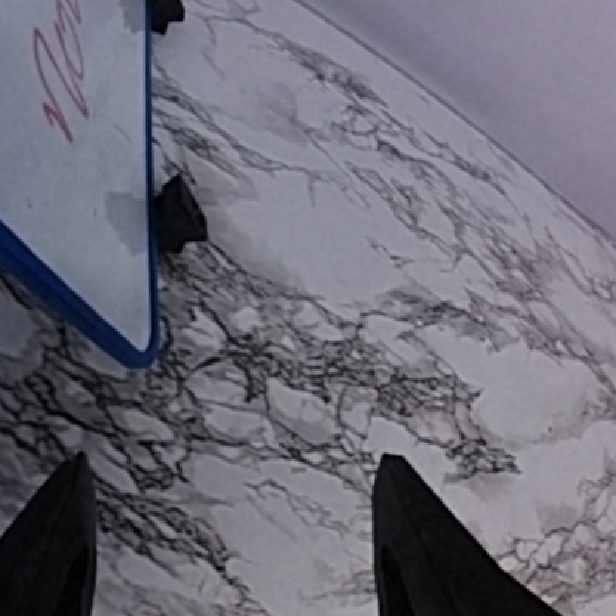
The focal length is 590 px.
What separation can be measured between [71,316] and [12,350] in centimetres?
6.9

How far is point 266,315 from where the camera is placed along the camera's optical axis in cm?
27.0

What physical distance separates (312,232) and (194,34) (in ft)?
0.476

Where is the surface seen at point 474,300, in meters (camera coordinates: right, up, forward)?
(0.112, 0.003, 0.386)

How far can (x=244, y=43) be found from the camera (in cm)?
35.5

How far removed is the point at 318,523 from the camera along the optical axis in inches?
9.48

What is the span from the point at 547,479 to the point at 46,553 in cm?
35.4

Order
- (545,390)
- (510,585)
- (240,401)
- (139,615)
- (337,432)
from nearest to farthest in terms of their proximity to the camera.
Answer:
(510,585), (139,615), (240,401), (337,432), (545,390)

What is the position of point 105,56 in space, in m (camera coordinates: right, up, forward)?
(-0.074, 0.092, 0.195)

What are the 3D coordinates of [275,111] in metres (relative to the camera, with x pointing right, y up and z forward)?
(-0.018, 0.118, 0.341)

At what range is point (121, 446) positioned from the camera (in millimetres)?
203

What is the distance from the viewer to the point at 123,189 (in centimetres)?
19.4

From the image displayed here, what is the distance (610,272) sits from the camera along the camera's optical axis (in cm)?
59.1

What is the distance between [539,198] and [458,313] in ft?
0.808

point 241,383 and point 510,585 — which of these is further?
point 241,383

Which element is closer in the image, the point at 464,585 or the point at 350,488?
the point at 464,585

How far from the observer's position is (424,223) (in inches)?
15.27

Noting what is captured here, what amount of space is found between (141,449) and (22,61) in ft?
0.461

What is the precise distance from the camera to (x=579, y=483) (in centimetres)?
38.0

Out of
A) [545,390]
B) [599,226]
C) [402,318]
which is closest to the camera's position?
[402,318]

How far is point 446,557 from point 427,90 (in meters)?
0.518

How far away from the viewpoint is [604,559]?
366 millimetres
